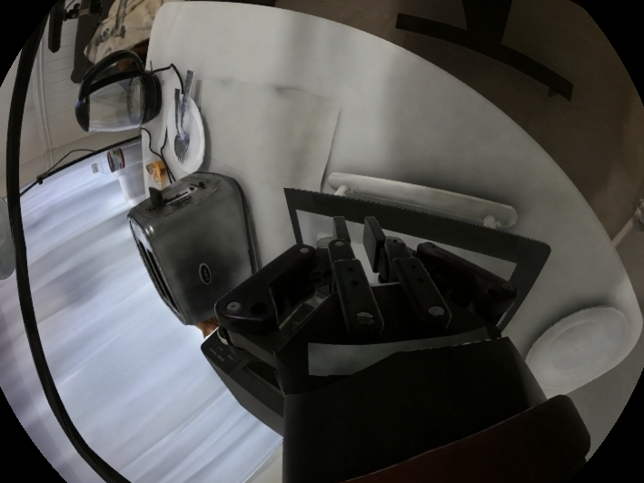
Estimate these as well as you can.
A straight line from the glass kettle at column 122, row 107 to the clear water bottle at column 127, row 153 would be 19.5 cm long.
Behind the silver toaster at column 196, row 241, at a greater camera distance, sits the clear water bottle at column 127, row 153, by 16.8 cm.
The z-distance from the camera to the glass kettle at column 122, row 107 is 34.5 cm.
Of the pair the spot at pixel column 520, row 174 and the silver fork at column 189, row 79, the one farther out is the silver fork at column 189, row 79.
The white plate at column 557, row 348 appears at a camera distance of 19.3 cm.
